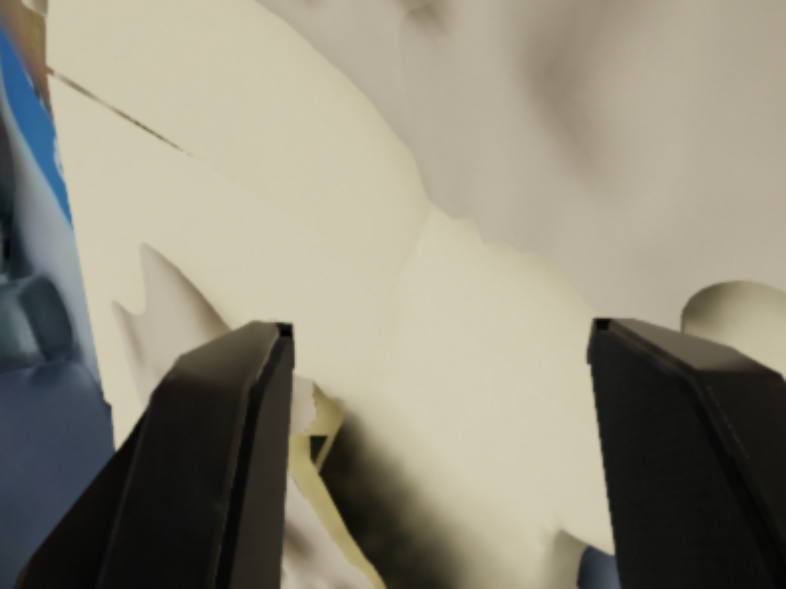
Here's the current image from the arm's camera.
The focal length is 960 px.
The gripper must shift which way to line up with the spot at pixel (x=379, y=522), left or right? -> left
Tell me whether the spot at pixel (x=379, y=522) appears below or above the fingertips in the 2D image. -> below
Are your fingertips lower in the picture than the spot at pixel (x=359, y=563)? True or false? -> false
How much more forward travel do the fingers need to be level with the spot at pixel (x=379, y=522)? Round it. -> 12cm
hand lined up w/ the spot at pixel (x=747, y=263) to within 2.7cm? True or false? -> false
